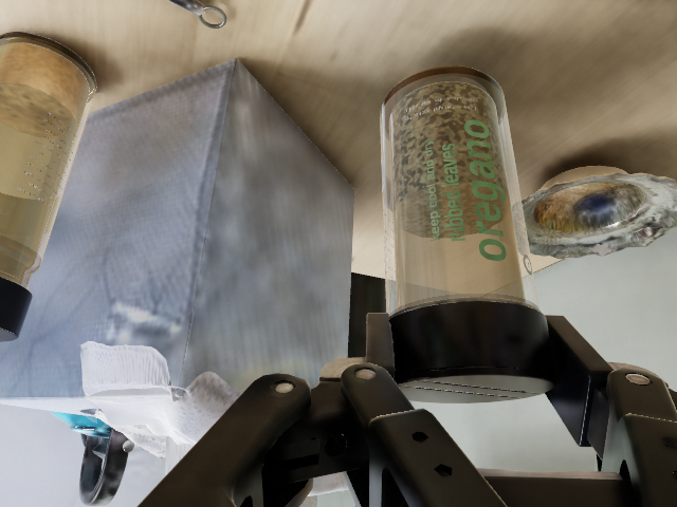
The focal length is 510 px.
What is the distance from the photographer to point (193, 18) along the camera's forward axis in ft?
0.620

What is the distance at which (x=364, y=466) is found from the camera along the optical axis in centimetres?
11.8

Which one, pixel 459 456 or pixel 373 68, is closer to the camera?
pixel 459 456

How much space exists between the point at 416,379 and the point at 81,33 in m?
0.181

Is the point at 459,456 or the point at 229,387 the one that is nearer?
the point at 459,456

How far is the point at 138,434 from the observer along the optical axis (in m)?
0.227

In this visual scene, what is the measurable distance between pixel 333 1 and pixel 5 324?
0.156m

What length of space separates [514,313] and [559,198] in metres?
0.171

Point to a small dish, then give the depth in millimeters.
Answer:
(559, 210), 291 millimeters

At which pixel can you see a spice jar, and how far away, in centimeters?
(423,163), 16.2 centimeters

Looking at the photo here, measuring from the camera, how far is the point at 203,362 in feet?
0.540

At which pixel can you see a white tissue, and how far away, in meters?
(113,369), 0.163 meters

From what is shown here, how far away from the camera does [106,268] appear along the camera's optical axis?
0.633 ft

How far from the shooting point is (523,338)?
0.136m

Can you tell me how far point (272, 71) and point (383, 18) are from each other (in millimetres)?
52

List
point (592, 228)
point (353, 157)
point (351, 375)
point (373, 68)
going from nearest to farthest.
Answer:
point (351, 375) < point (373, 68) < point (353, 157) < point (592, 228)

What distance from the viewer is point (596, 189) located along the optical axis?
276 mm

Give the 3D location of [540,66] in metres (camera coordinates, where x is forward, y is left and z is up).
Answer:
(0.200, -0.079, 0.073)

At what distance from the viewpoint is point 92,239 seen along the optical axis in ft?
0.670

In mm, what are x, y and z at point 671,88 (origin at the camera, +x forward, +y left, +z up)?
(206, -134, 67)
